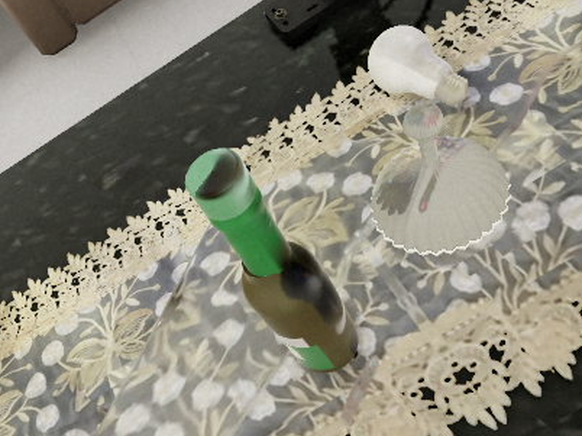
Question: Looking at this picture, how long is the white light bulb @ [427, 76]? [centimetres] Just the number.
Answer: 7.8

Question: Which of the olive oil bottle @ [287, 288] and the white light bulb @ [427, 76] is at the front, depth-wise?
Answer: olive oil bottle

